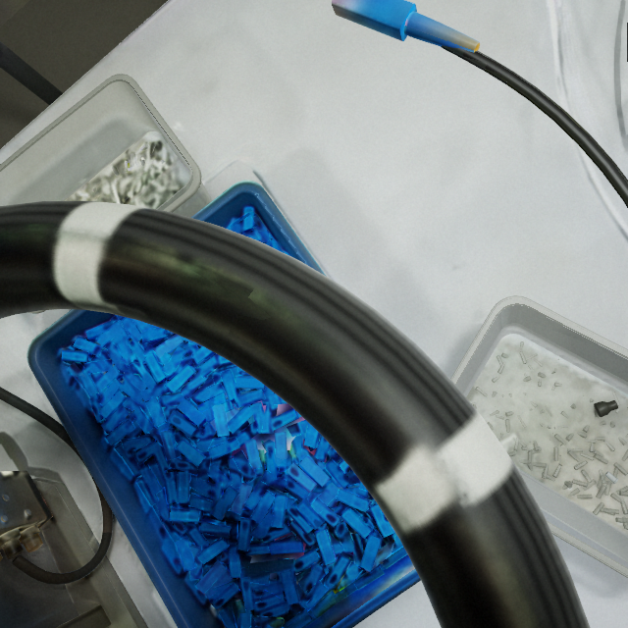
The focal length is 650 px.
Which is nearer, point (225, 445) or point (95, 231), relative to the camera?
point (95, 231)

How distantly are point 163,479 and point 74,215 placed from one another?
374 mm

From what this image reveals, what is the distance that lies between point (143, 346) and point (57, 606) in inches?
8.11

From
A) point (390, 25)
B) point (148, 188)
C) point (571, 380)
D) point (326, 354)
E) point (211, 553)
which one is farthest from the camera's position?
point (148, 188)

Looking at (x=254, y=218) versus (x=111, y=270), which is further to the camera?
(x=254, y=218)

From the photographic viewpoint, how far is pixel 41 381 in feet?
1.702

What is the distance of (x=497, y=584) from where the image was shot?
0.134 m

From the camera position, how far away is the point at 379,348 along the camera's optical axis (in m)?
0.151

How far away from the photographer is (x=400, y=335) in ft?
0.531

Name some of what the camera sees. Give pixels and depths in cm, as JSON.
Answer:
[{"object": "black hose", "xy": [51, 578], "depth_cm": 44.9}, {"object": "blue connector shell", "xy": [227, 499], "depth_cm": 48.7}]

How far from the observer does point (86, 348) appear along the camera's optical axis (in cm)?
53.1

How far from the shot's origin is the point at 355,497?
0.475m

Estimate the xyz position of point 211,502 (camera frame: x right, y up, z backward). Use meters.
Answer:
(-0.078, -0.144, -0.495)

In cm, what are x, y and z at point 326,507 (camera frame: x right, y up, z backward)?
(0.9, -14.3, -47.7)

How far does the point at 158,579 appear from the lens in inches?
18.70

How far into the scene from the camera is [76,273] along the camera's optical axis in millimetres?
167

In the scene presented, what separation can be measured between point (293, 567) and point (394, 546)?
7.8 cm

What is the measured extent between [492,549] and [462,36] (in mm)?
134
